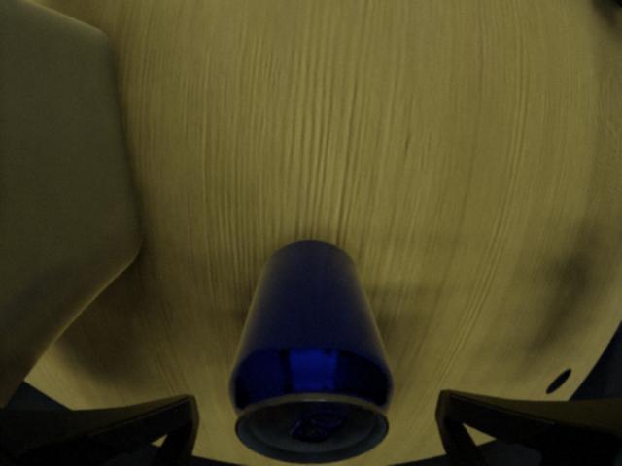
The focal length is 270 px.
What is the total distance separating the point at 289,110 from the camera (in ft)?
0.47

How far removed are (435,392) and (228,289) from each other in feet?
0.78

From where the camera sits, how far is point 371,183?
6.22 inches

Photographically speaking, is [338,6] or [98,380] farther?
[98,380]

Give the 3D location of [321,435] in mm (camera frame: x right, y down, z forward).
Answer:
(4, 72, 78)

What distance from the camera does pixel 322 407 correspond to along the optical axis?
71 millimetres

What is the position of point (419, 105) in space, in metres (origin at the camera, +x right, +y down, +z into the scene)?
(0.065, -0.077, 0.141)

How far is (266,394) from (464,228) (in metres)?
0.16

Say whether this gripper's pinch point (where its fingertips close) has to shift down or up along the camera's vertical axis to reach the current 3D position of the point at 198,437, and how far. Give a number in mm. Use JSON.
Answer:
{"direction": "down", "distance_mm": 205}

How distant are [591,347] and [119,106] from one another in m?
0.67

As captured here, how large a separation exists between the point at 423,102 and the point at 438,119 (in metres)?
0.01

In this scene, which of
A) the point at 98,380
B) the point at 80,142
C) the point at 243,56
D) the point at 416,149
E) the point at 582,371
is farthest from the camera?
the point at 582,371

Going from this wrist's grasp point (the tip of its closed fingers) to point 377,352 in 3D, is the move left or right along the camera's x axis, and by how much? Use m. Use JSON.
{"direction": "right", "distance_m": 0.019}

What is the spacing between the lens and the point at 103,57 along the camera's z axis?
4.35 inches

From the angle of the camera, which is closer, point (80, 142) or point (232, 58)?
point (80, 142)

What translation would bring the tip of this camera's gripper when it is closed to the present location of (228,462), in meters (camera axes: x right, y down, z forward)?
(-0.131, 0.287, 0.215)

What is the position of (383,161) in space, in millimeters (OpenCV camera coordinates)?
(43, -43, 153)

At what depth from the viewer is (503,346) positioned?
214mm

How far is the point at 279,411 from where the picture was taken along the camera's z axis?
0.235ft

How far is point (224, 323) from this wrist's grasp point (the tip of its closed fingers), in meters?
0.13

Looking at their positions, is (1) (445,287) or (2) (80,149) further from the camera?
(1) (445,287)

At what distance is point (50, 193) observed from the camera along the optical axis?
0.08 m

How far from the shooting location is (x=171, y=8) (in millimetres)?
114

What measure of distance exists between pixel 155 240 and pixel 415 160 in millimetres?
181

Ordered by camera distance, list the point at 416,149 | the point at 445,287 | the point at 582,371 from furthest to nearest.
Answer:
the point at 582,371 > the point at 445,287 > the point at 416,149

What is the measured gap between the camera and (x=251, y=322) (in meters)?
0.10

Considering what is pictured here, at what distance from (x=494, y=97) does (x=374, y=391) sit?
18.6cm
